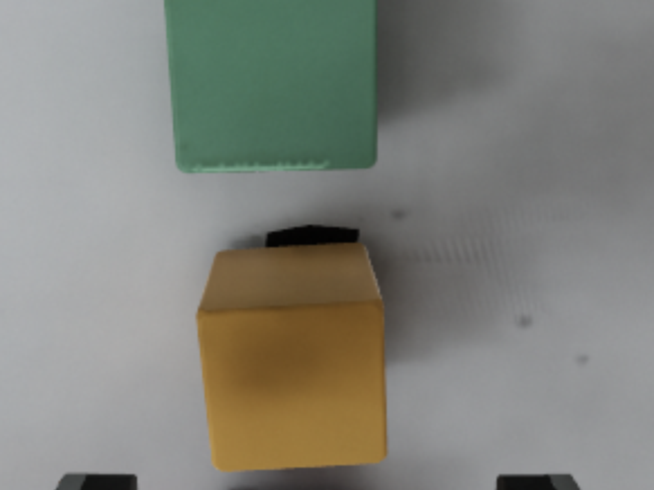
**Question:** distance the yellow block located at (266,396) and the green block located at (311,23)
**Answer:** Roughly 0.093 metres.

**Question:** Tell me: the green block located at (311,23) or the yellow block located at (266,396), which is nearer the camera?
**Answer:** Closer: the green block

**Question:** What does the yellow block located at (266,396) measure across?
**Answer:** Looks like 0.046 metres.

